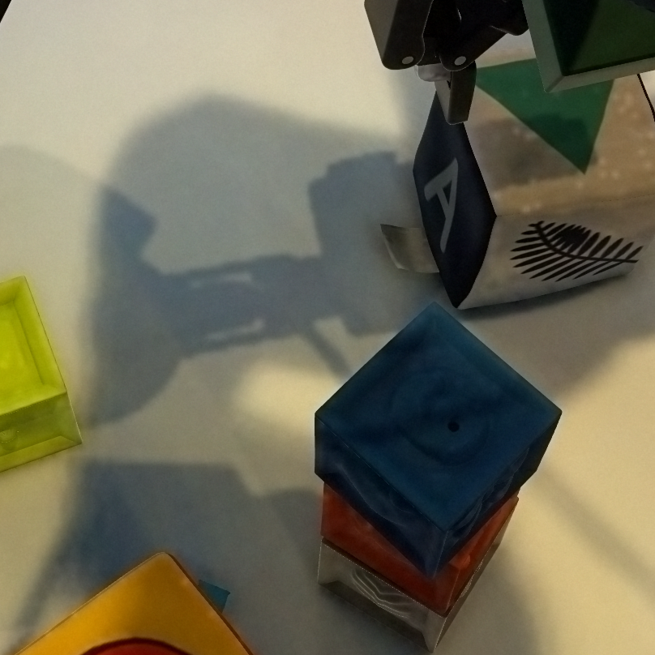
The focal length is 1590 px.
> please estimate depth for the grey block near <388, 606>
59.9cm
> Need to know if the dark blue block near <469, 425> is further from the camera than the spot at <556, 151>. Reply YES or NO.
NO
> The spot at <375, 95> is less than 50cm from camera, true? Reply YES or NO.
NO
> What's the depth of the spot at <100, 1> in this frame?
74.5cm
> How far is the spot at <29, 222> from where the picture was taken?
69.2cm
